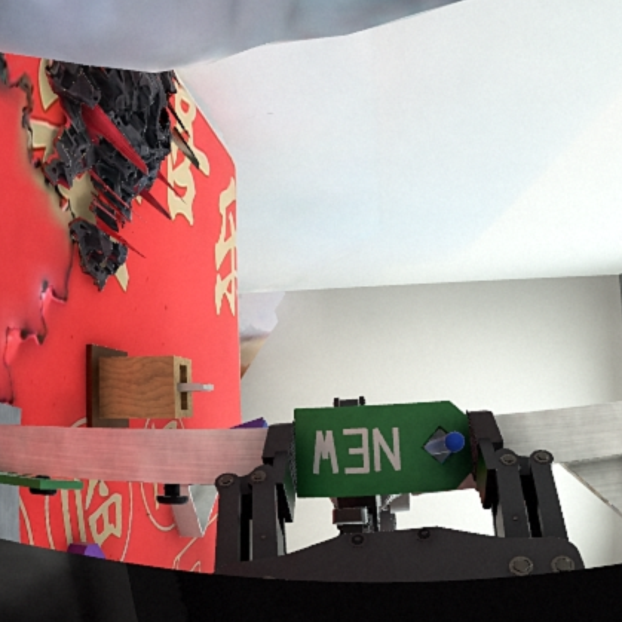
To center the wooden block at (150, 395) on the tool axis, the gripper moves 17.1 cm left and 11.9 cm down.
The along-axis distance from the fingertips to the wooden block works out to 18.6 cm.
